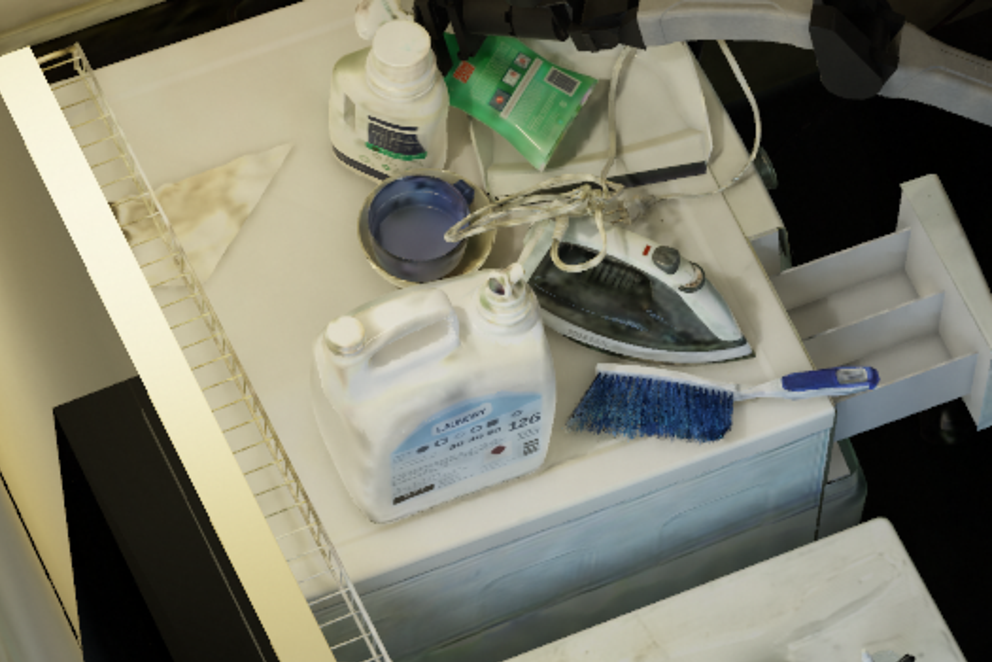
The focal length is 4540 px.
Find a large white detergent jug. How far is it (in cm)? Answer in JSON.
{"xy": [416, 417], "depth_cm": 442.9}
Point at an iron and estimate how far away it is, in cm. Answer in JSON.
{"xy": [586, 297], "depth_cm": 462.3}
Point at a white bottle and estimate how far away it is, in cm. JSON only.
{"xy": [399, 139], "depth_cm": 467.3}
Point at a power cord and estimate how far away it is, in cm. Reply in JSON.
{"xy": [632, 214], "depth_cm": 472.6}
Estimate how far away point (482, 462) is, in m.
4.536
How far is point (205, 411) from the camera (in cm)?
374.4
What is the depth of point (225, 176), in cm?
476.7
